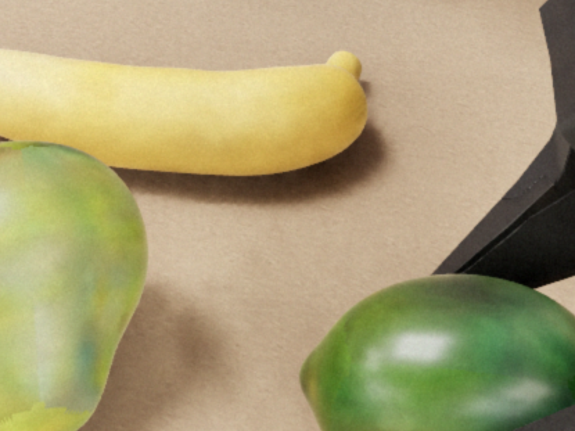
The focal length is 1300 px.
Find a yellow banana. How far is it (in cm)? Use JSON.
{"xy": [313, 121], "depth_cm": 43.5}
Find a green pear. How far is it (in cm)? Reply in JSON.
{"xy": [32, 230], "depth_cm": 32.6}
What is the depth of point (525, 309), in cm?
32.2
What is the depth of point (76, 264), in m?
0.331
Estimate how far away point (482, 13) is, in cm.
56.1
